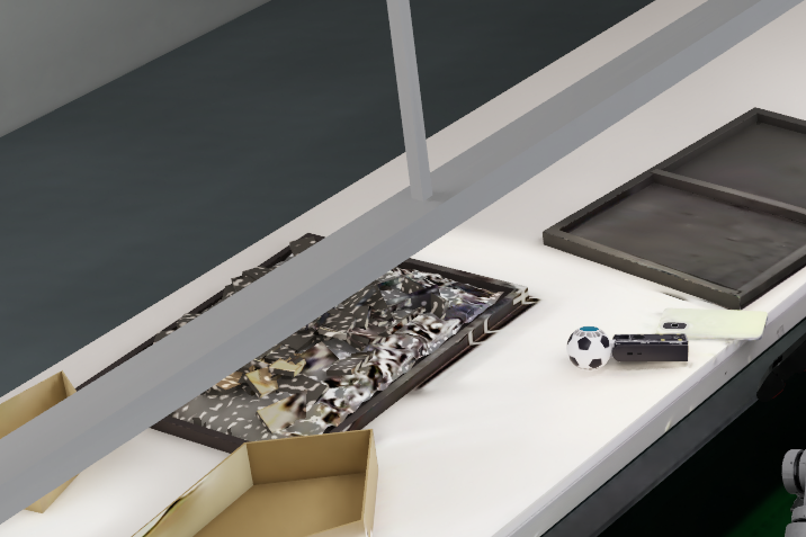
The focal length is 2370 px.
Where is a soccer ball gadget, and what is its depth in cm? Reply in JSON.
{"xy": [588, 357], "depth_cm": 341.2}
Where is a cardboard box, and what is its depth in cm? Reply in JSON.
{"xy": [295, 536], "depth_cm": 313.4}
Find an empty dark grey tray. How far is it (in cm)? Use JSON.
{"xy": [781, 221], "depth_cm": 379.6}
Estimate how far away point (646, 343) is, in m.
3.423
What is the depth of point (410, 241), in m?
2.474
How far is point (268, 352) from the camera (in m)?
3.442
